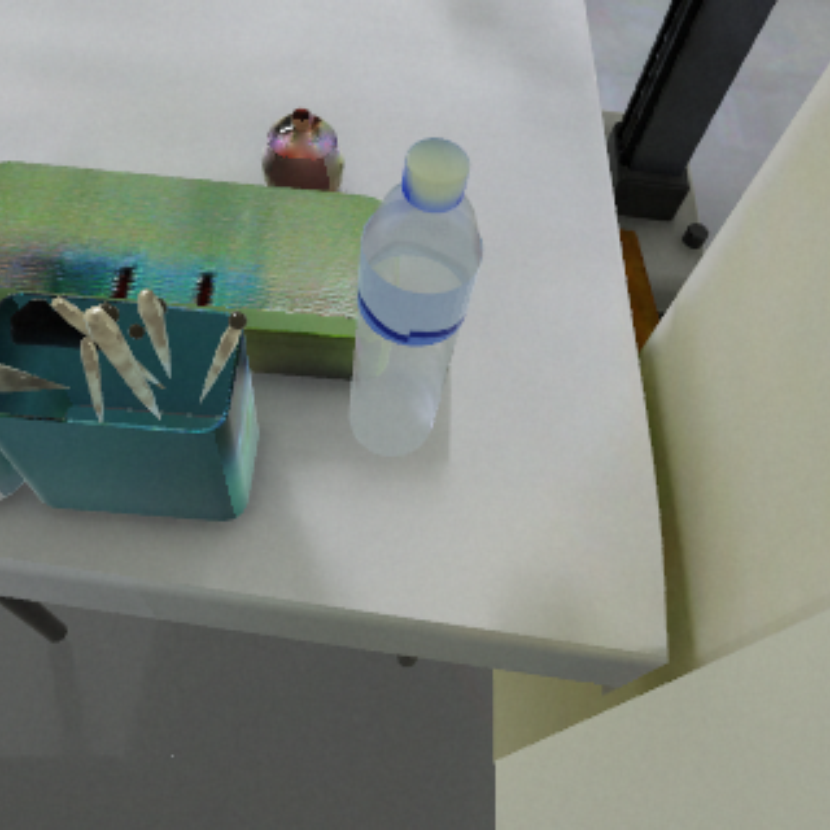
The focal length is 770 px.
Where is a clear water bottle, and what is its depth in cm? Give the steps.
Pixel: (421, 307)
Edge pixels: (358, 292), (469, 301)
Size in the image = √((469 - 358)² + (301 - 292)²) = 111 px
True size ≈ 5.9 cm
Distance = focal length × true size / size in the image = 770 × 5.9 / 111 = 40.9 cm
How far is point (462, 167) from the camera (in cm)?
34.6
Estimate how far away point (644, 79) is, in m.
1.28
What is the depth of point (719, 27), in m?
1.11
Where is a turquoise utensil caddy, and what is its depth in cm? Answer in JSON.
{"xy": [107, 455], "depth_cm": 42.4}
